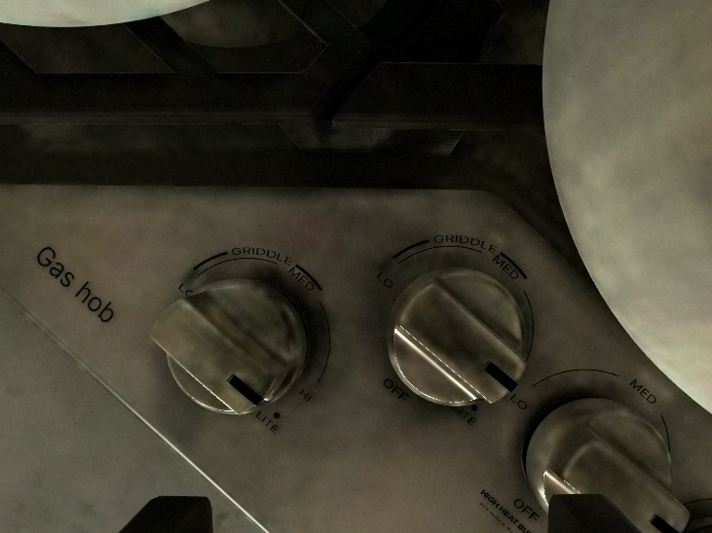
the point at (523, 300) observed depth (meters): 0.179
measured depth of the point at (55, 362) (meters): 0.208
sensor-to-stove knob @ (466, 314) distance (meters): 0.143
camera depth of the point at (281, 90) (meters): 0.156
